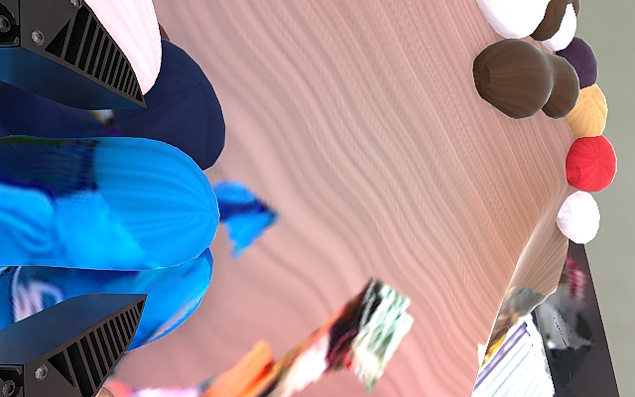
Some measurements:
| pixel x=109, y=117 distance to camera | 19.2 centimetres |
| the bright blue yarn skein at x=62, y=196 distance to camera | 17.6 centimetres |
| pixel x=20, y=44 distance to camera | 10.4 centimetres |
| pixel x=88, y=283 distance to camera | 19.5 centimetres |
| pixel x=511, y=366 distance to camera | 78.7 centimetres |
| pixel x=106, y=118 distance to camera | 19.2 centimetres |
